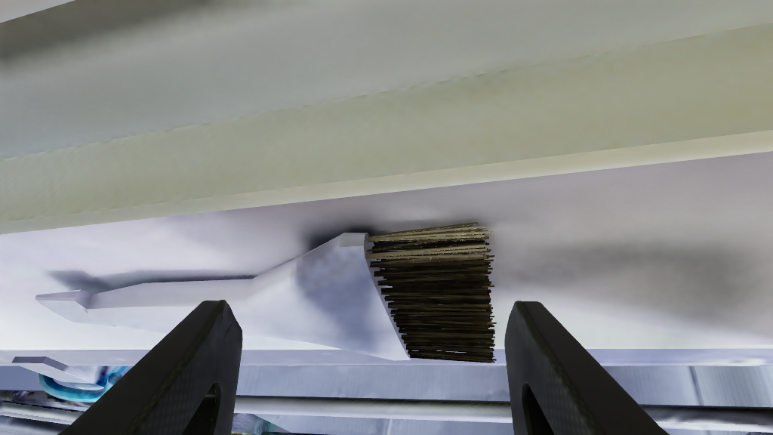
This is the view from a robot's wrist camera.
is the gripper right of the brush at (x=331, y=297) Answer: yes
Does the spot at (x=523, y=223) appear on the left or right relative to the tool tip? Answer: right
What lateral offset separates the spot at (x=577, y=201) from the gripper's fingertips? Answer in millimeters. Answer: right 44 mm
Relative to the gripper, is the spot at (x=716, y=161) on the left? Answer: no
